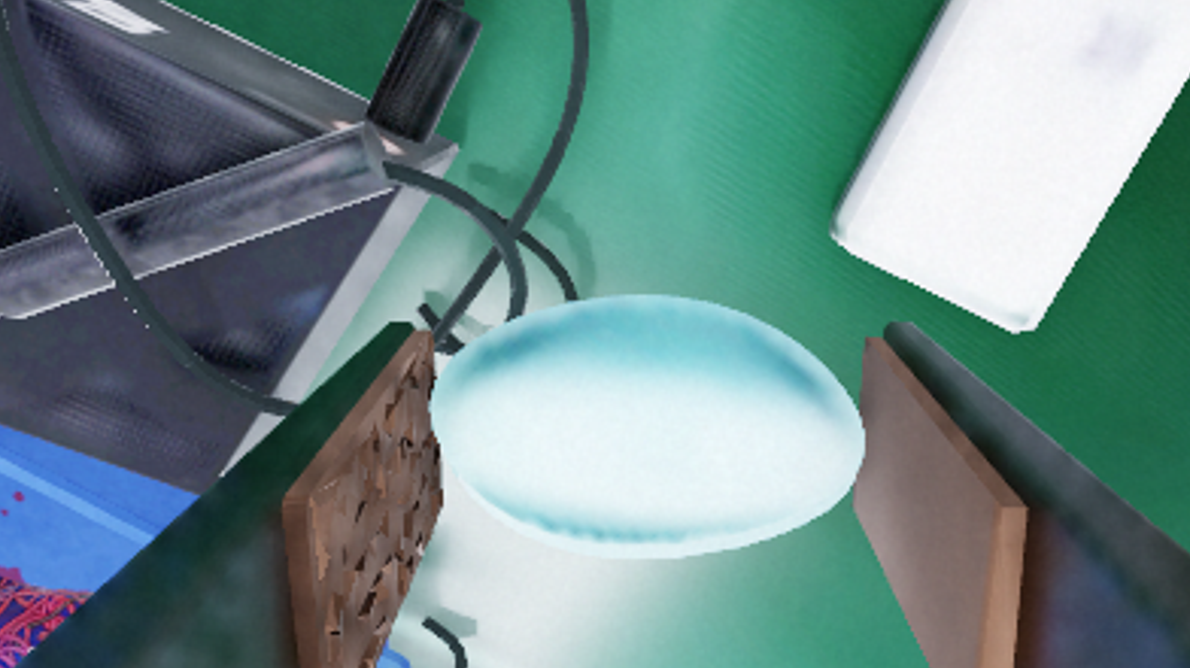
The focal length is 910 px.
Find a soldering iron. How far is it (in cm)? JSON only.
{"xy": [262, 192], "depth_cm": 22.4}
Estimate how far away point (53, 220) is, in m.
0.24
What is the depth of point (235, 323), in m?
0.25
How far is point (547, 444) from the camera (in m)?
0.12
